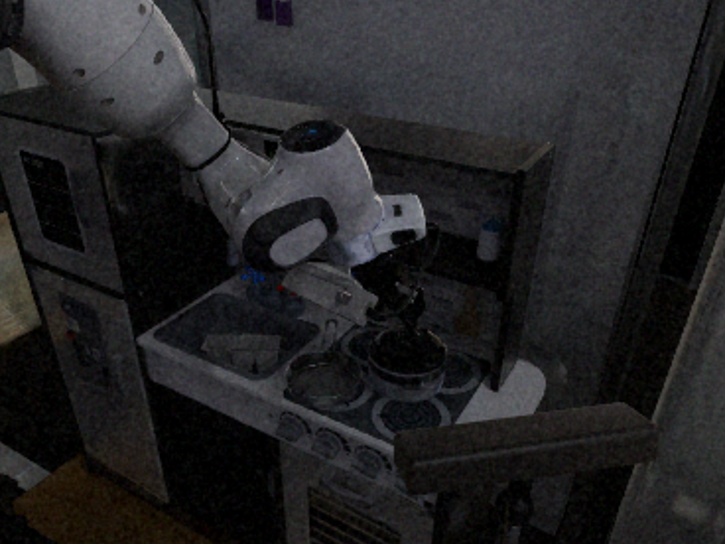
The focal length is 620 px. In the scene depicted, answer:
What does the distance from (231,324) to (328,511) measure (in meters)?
0.405

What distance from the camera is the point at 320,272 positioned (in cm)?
76.9

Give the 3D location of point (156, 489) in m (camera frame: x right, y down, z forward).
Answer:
(-0.446, 0.470, 1.299)

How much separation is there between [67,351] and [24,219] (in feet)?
0.961

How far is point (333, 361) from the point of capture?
101.6cm

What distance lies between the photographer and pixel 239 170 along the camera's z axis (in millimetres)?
718

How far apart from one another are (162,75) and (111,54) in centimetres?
4.4

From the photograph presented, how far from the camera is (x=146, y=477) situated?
4.270ft

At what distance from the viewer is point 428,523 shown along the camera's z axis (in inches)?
35.71

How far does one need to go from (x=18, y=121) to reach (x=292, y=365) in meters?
0.595

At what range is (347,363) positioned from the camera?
1004 millimetres

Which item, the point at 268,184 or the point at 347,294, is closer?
the point at 268,184

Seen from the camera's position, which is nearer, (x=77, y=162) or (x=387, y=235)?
(x=387, y=235)

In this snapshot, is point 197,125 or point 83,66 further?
point 197,125

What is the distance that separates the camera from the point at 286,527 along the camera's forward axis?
112.8 cm

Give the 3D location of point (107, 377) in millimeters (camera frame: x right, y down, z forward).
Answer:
(-511, 211, 1209)

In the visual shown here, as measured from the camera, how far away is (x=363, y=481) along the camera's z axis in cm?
95.0
